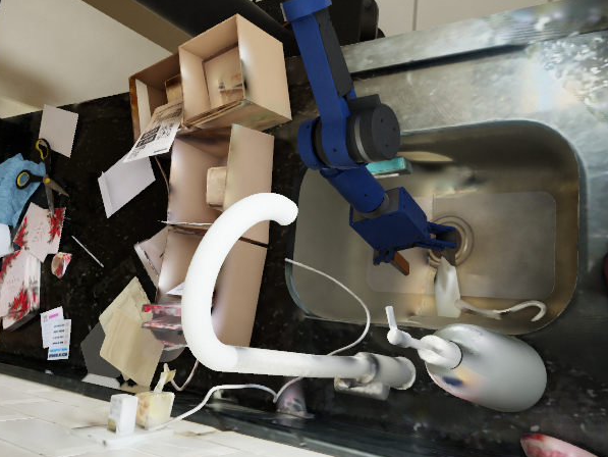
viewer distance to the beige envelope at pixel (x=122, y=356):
1117mm
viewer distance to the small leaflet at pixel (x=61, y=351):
1231mm
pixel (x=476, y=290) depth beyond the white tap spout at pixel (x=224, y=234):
443mm
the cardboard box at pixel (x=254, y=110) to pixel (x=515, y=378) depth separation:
275mm
